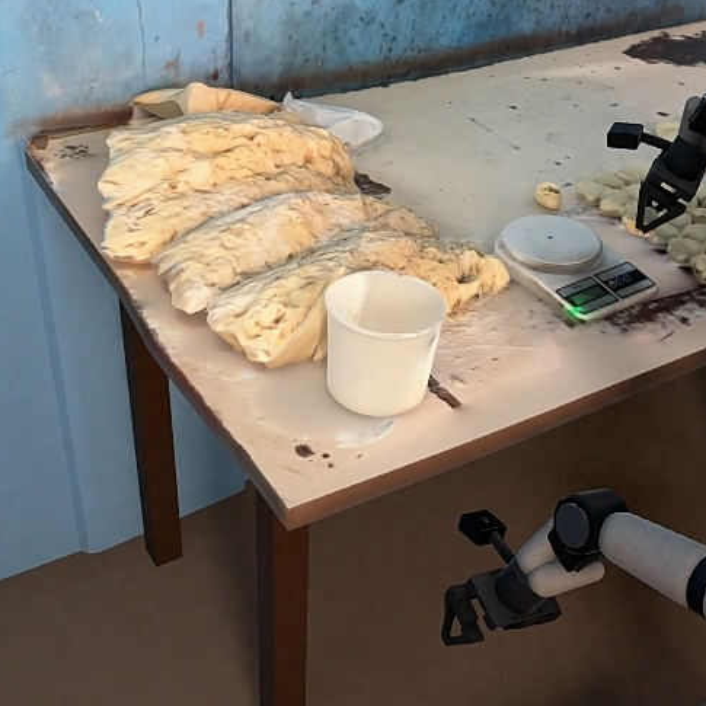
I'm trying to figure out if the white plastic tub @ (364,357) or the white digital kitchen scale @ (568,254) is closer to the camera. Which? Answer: The white plastic tub
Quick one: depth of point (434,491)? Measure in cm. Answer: 249 cm
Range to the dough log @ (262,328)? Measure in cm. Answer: 131 cm
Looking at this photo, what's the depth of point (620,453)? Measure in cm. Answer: 262 cm
